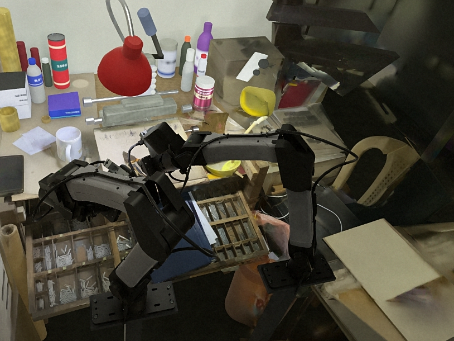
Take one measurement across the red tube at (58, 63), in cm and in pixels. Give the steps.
Real size ≈ 23.9 cm
Opposite edges: (55, 32), (61, 89)
Size in pixels = √((61 - 55)² + (89 - 32)²) = 57 px
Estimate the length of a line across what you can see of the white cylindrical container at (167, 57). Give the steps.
Real size ≈ 19.2 cm
Opposite edges: (165, 78), (169, 38)
Size in pixels = √((169 - 165)² + (78 - 38)²) = 40 px
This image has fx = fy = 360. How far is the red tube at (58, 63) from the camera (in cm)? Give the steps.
Distance from the camera = focal length · real size / size in pixels = 360 · 23.9 / 57 = 150.9 cm
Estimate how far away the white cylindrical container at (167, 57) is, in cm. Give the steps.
Distance from the camera = focal length · real size / size in pixels = 360 · 19.2 / 40 = 172.8 cm
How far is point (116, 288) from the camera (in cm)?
78.1
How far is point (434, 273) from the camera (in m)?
1.18
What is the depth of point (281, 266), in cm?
100.6
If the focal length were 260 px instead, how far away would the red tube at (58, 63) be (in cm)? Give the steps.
Distance from the camera = focal length · real size / size in pixels = 260 · 23.9 / 57 = 109.0 cm
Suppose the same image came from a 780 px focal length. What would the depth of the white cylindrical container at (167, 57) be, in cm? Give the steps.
Distance from the camera = focal length · real size / size in pixels = 780 · 19.2 / 40 = 374.4 cm
